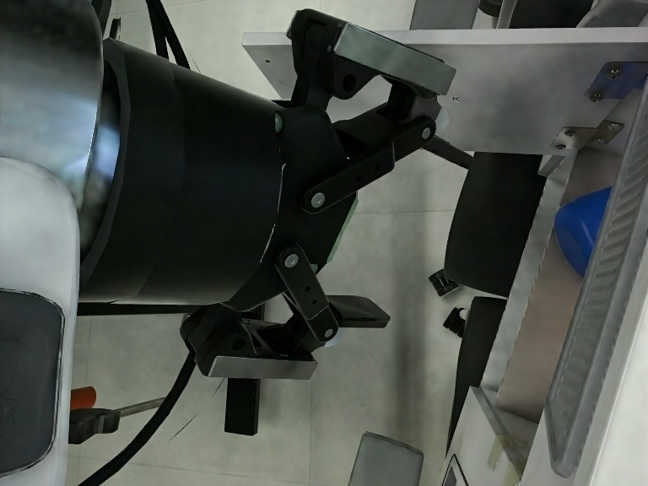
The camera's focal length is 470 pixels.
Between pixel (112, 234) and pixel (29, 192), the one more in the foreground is pixel (29, 192).
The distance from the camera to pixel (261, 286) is 0.18 m.
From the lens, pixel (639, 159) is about 0.19 m away.
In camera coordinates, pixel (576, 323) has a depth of 0.21 m.
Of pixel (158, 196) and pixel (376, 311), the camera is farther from pixel (376, 311).
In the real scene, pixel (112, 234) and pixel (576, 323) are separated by 0.19 m, point to point.
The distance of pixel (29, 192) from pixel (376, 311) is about 0.19 m.
